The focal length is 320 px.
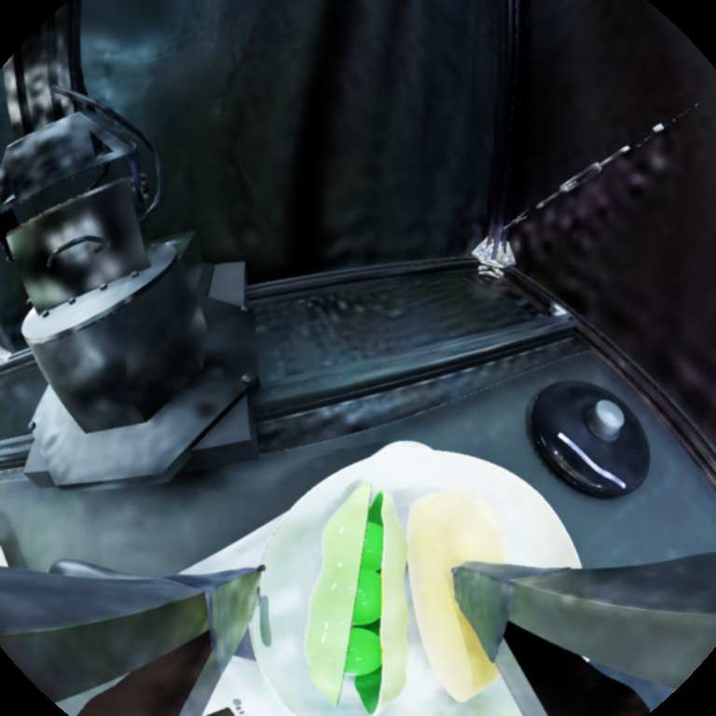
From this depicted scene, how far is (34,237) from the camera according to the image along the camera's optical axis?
0.10 metres

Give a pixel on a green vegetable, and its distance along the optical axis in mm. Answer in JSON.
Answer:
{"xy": [364, 597], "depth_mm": 83}

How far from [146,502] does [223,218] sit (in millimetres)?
296

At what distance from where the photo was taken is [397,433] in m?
0.21

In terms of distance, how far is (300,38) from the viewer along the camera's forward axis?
198 millimetres

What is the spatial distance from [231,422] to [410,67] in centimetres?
36.8

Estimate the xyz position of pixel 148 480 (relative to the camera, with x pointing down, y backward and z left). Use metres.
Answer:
(0.067, -0.137, 0.114)

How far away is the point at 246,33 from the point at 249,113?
110mm

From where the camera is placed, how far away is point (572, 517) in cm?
14.9

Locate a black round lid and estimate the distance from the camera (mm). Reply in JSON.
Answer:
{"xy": [585, 431], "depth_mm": 182}

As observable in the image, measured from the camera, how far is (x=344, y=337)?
293 mm

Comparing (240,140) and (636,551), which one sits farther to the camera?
(240,140)

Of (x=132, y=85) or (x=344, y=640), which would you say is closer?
(x=344, y=640)

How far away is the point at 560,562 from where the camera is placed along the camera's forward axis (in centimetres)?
8.8

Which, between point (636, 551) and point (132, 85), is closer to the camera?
point (636, 551)

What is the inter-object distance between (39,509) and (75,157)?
24.4 centimetres

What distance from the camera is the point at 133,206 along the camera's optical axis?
0.441ft

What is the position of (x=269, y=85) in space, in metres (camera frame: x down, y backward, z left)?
(-0.275, -0.228, 0.089)

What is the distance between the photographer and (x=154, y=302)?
0.15 metres
